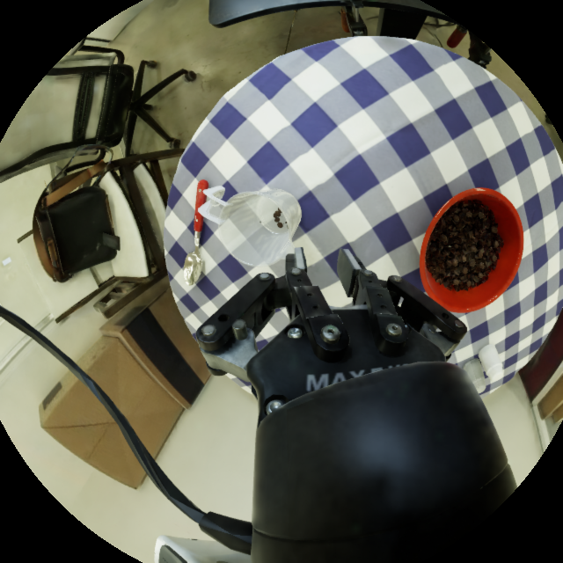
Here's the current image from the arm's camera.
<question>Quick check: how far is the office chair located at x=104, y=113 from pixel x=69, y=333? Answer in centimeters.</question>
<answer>about 105.1 cm</answer>
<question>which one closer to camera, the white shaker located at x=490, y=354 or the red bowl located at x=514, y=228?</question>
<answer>the red bowl</answer>
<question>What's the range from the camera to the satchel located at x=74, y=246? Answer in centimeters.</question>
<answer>about 59.1 cm</answer>
